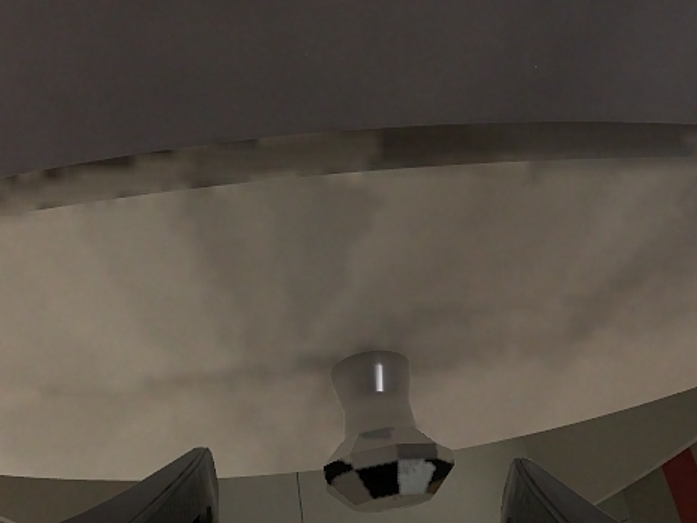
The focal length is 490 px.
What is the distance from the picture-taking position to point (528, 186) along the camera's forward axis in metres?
0.069

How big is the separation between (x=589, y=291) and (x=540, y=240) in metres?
0.025

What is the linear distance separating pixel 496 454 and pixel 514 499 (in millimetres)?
671

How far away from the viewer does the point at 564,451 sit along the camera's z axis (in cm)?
54.9

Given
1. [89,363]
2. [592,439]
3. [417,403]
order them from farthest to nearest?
[592,439] → [417,403] → [89,363]

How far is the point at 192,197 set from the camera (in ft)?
0.207

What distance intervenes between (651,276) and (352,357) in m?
0.067

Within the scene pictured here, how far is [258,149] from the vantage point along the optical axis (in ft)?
0.220

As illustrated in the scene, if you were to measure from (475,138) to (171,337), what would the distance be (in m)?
0.064

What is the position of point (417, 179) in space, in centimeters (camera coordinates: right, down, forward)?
(0.9, -1.1, 6.5)

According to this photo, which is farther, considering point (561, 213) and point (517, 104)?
point (561, 213)

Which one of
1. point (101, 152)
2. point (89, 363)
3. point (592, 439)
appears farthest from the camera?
point (592, 439)

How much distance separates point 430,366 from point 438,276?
0.110 ft

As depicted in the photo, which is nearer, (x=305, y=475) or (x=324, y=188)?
(x=324, y=188)

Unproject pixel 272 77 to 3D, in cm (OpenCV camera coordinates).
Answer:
(-0.7, -1.7, 4.4)

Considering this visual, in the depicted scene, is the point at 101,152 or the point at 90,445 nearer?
the point at 101,152

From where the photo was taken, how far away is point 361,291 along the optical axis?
0.083m

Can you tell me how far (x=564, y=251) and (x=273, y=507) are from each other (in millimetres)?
672

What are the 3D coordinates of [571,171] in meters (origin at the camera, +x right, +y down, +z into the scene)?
(0.033, -0.013, 0.067)

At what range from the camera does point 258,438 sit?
5.15 inches

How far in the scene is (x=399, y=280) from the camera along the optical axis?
8.2cm

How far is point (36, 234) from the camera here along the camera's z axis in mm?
64

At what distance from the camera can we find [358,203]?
0.222ft
